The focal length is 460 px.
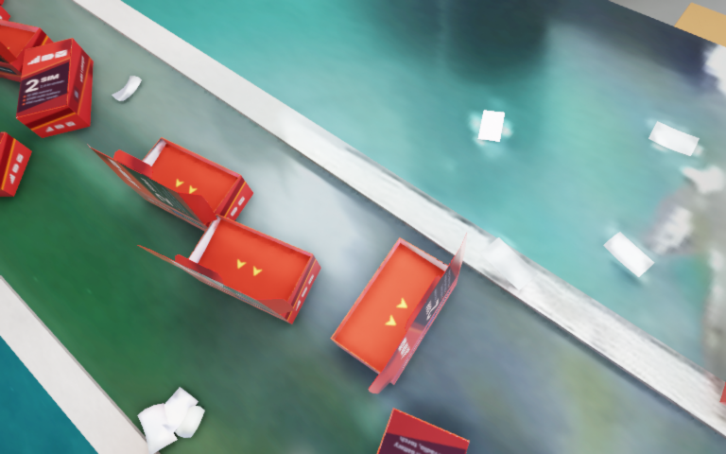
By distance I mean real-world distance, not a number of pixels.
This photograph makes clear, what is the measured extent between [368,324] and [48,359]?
40.9cm

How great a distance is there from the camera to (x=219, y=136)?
2.282 ft

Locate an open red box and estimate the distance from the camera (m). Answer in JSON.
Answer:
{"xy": [408, 280], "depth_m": 0.538}

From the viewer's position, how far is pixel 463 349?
0.534 meters

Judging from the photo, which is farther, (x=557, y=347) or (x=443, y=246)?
(x=443, y=246)

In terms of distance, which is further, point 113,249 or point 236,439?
point 113,249

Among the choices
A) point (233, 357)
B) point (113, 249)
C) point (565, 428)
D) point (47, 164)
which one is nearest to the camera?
point (565, 428)

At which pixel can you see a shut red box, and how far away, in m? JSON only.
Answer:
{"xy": [67, 72], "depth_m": 0.710}

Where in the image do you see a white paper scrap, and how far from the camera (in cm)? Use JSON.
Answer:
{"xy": [508, 262], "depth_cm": 55.9}

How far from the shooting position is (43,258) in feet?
2.115

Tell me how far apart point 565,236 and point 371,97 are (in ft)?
1.103

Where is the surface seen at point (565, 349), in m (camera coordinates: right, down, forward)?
(0.232, 0.140, 0.522)

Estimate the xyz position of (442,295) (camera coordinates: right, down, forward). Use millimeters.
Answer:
(87, 74, 495)

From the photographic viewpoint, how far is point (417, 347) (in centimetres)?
54.0

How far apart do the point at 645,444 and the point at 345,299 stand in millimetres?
357

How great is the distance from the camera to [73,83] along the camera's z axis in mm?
712

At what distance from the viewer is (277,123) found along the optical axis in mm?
682

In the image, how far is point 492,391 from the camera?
0.513 meters

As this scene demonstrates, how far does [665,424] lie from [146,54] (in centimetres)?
90.7

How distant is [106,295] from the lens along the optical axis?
611mm
